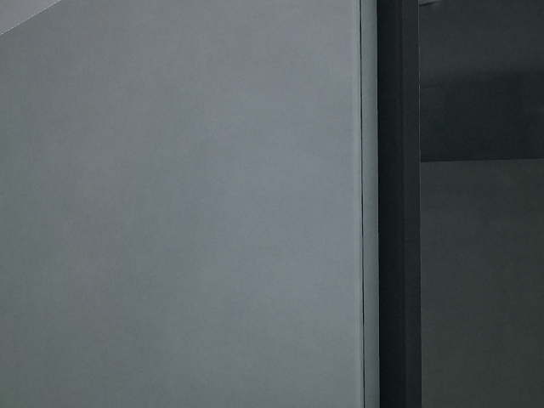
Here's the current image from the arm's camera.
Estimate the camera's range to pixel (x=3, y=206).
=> 17.3 centimeters
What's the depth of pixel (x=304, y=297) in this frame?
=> 8.1 centimeters
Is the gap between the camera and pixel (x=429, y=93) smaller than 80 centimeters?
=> yes
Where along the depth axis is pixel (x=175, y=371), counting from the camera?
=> 10.9 centimeters
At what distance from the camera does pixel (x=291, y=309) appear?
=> 8.3 centimeters
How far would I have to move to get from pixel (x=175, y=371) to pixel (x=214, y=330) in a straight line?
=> 1.9 centimeters
